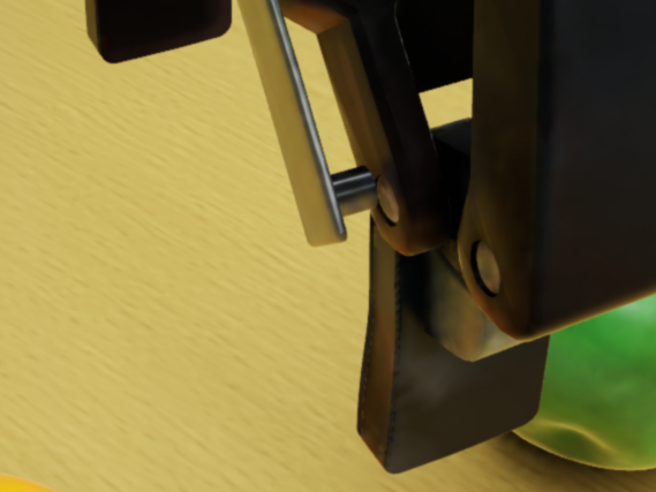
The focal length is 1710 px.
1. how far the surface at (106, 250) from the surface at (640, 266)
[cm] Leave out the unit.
37.6
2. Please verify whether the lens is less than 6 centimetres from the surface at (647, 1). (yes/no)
No.
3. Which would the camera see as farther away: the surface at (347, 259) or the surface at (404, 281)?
surface at (347, 259)
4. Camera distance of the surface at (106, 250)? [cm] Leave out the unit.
51.6
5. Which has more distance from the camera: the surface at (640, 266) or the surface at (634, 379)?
surface at (634, 379)
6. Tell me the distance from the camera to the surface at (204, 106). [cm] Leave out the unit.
57.6
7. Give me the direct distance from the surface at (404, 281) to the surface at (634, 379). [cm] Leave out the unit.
23.2
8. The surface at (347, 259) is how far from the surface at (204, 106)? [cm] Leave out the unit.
9.4
